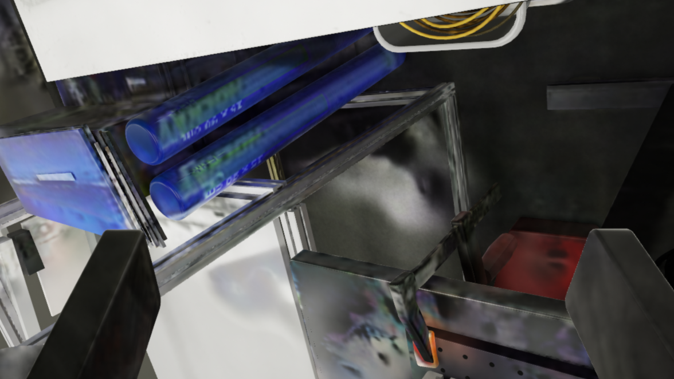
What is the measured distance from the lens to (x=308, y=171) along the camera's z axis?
1.071 meters

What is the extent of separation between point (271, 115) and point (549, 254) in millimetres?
868

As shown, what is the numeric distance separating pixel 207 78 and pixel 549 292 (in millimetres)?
1099

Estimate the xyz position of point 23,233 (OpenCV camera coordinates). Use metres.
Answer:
(-0.764, 0.108, 1.277)

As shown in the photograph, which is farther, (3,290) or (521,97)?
(521,97)

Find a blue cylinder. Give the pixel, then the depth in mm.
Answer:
[180, 114], 941 mm

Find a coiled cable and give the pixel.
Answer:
(496, 11)

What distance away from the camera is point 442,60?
4.998 feet

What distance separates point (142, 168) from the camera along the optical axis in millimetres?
1035

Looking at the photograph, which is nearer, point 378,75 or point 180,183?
point 180,183

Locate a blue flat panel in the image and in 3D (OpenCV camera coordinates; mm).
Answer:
(45,200), at (-614, 22, 1106)

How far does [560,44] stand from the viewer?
1329mm

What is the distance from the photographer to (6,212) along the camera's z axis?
1290 mm

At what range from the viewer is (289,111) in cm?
117.0

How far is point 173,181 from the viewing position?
3.045 feet

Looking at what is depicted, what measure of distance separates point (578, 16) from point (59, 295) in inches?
58.54

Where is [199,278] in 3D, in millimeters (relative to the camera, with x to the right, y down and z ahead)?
(-328, 213, 1260)

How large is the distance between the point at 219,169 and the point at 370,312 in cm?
53.1

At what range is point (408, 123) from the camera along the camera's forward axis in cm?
134.5

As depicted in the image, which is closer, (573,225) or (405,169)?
(573,225)
